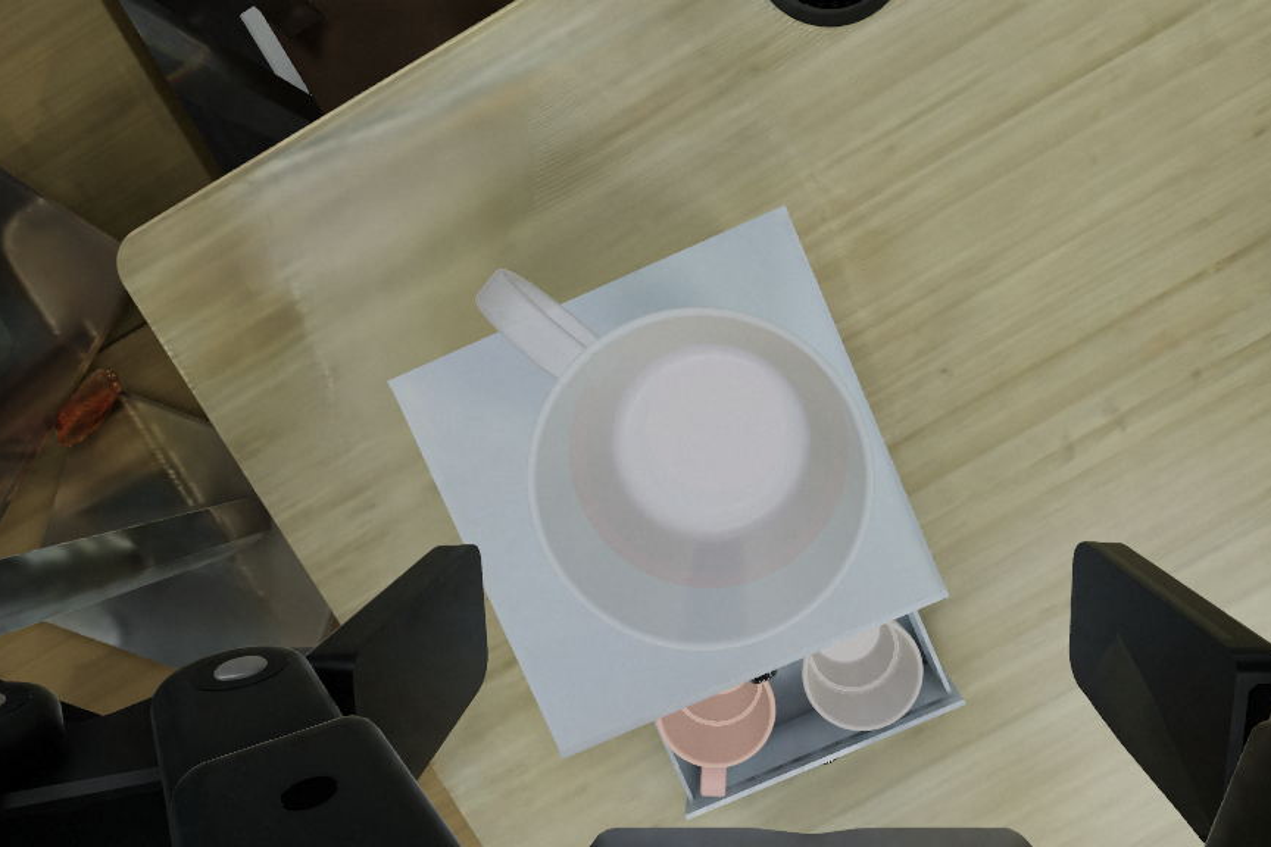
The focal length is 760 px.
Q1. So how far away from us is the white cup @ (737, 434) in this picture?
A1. The white cup @ (737, 434) sits about 23.0 cm away.

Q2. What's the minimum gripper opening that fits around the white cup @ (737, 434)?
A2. Roughly 7.3 cm.

